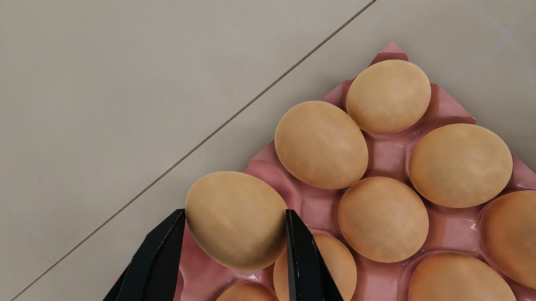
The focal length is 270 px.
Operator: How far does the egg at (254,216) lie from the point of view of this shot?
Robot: About 11.0 cm.
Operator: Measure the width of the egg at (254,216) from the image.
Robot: About 4.3 cm.
